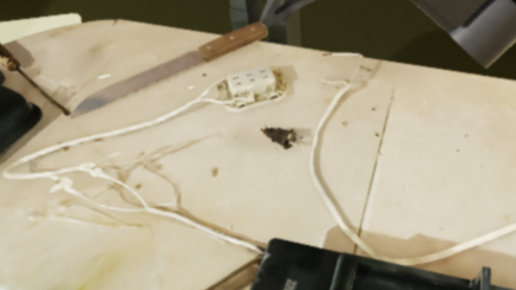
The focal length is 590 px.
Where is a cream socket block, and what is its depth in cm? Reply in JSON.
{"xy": [259, 78], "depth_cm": 86.8}
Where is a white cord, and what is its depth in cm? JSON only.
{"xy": [66, 182], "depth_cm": 70.9}
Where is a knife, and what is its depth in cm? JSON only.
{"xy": [116, 92], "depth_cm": 88.0}
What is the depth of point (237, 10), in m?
1.32
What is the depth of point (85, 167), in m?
0.71
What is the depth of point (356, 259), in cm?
60.6
